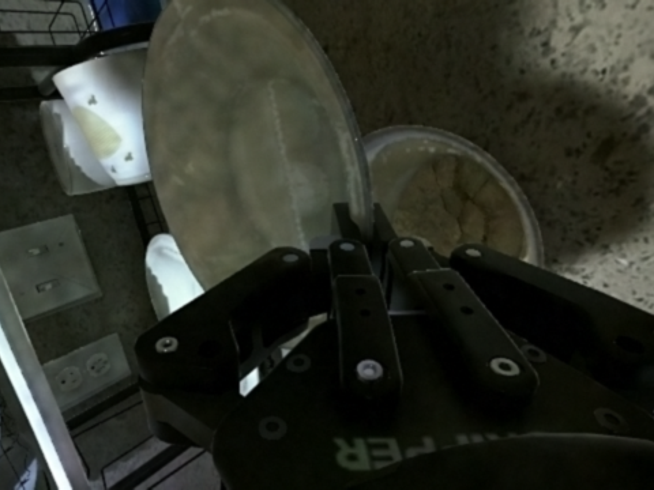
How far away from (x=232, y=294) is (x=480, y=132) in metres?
0.223

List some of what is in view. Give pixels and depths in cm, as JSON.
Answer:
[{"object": "food", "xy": [503, 230], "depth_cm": 24.9}]

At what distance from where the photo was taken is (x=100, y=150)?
1.071 ft

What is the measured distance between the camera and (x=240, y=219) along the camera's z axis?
0.869 ft

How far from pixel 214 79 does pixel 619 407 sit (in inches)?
8.72

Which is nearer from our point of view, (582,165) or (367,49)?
(582,165)

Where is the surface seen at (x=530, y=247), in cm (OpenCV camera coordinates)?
(10.0, 0.1, 20.6)

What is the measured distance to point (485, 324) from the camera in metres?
0.090

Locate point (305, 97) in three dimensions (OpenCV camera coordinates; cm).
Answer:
(-1.1, -7.2, 19.4)

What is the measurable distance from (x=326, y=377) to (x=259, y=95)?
0.177m

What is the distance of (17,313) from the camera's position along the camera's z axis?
0.291 metres

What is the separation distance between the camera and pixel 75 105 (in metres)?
0.310

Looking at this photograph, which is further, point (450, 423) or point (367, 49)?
point (367, 49)

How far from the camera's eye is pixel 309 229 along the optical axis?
0.224 meters

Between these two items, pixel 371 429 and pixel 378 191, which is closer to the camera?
pixel 371 429

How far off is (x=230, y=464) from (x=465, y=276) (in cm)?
8.8

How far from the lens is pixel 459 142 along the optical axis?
206 millimetres

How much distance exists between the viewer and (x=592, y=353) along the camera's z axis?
9.7cm
